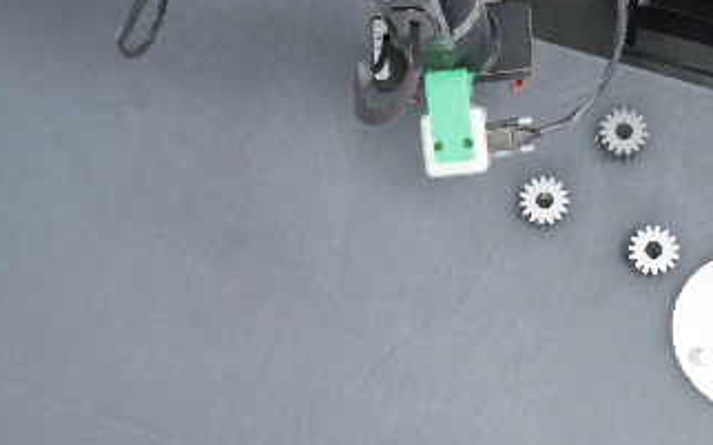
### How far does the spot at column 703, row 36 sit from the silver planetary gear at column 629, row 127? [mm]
759

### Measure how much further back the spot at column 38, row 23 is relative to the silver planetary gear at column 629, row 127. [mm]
130

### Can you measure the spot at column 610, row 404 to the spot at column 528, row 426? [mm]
72

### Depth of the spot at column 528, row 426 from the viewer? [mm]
671

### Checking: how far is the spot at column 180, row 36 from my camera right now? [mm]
795

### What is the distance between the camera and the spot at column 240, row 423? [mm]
709

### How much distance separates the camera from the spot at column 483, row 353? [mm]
689

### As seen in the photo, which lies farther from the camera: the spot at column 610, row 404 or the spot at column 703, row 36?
spot at column 703, row 36

